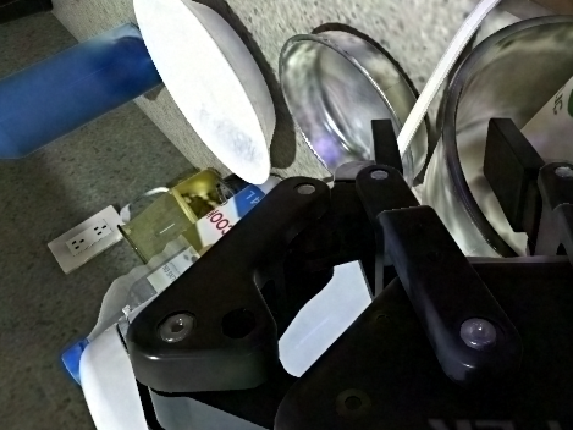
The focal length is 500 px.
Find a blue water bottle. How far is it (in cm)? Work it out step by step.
Location: (11, 117)
Edge pixels: (39, 61), (72, 131)
Span in pixels = √((72 - 39)² + (131 - 61)²) = 77 px
Real span ≈ 10.0 cm
Depth = focal length · real span / span in pixels = 500 · 10.0 / 77 = 64.9 cm
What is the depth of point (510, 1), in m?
0.235
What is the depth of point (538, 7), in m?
0.233
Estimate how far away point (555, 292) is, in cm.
9.0
